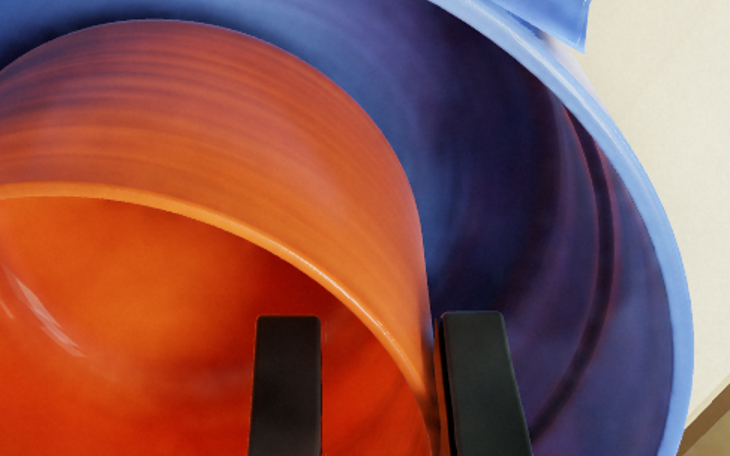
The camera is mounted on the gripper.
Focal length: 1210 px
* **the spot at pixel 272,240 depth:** 11.1 cm
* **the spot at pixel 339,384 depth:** 17.7 cm
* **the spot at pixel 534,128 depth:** 16.4 cm
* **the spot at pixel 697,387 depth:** 19.3 cm
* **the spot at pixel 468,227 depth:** 17.3 cm
